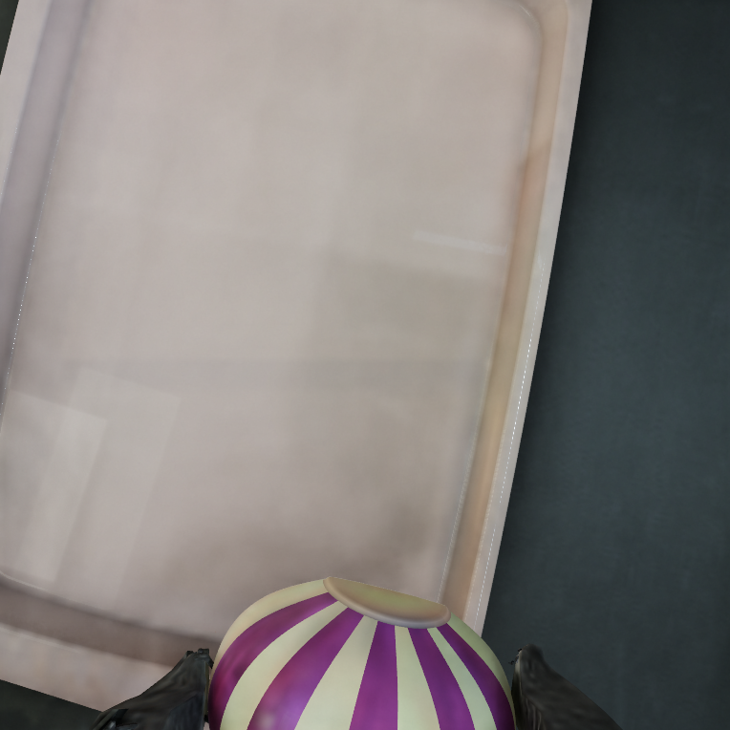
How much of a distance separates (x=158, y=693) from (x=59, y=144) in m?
0.143

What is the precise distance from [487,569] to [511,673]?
0.035m

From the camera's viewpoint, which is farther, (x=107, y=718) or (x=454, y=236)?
(x=454, y=236)

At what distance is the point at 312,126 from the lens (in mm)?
166

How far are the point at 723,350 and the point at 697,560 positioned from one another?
0.059m

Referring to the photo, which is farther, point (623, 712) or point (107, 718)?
point (623, 712)

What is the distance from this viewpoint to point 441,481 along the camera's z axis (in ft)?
0.532

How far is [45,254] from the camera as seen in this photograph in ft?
0.540

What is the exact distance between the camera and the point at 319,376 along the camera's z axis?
16.3cm

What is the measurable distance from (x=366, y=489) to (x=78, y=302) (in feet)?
0.309

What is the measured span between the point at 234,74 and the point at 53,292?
0.079m

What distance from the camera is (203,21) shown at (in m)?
0.168

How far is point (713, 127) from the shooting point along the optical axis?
0.556 ft

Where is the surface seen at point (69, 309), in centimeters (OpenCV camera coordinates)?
(-8.1, -1.5, 16.4)

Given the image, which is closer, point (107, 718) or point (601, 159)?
point (107, 718)

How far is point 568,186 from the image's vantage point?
16.9 cm

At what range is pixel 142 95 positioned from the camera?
0.167 meters

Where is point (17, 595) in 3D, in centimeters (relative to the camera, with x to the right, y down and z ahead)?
(-9.2, 6.1, 15.8)

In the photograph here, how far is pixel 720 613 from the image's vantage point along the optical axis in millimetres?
164

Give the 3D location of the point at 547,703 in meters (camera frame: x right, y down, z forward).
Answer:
(0.029, 0.054, 0.094)
